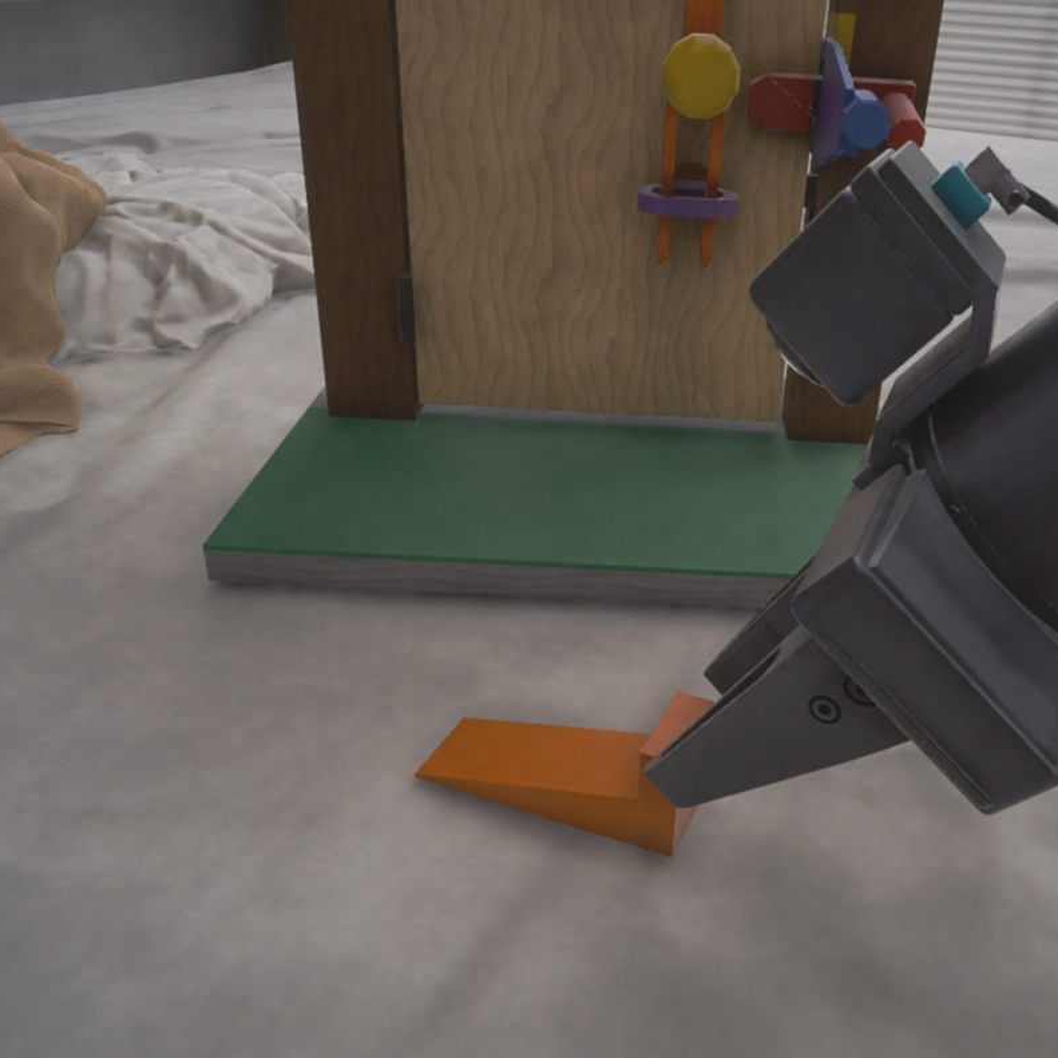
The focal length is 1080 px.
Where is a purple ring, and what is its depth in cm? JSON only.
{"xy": [693, 193], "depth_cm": 38.9}
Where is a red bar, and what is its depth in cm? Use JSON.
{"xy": [796, 110], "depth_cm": 38.4}
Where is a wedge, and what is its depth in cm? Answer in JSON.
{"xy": [565, 768], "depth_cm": 27.3}
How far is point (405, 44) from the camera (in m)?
0.381
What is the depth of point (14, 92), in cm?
129.8
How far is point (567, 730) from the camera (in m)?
0.289
